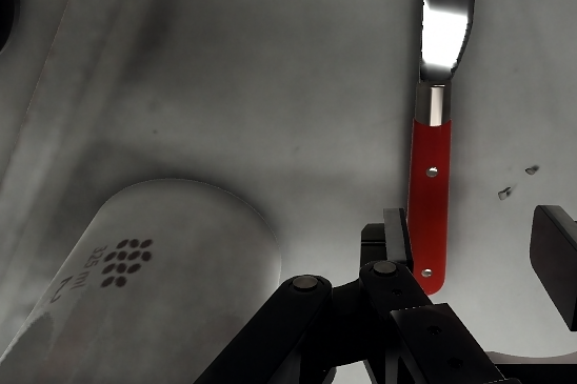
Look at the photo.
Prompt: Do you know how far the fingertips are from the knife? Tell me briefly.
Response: Close to 71 millimeters.

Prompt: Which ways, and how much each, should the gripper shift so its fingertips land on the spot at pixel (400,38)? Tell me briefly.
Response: Roughly 21 millimeters left, 58 millimeters up and 30 millimeters forward.

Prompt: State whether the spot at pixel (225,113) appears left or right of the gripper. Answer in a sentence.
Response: Pretty sure it's left.

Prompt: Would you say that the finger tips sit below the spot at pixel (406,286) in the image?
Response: No.

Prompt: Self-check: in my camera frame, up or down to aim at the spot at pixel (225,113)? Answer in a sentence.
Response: I'd say up.

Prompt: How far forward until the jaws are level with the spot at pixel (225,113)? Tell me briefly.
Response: 35 millimeters in the pointing direction.

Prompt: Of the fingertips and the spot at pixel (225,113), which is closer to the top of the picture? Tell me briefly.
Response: The spot at pixel (225,113) is closer to the top edge than the fingertips.

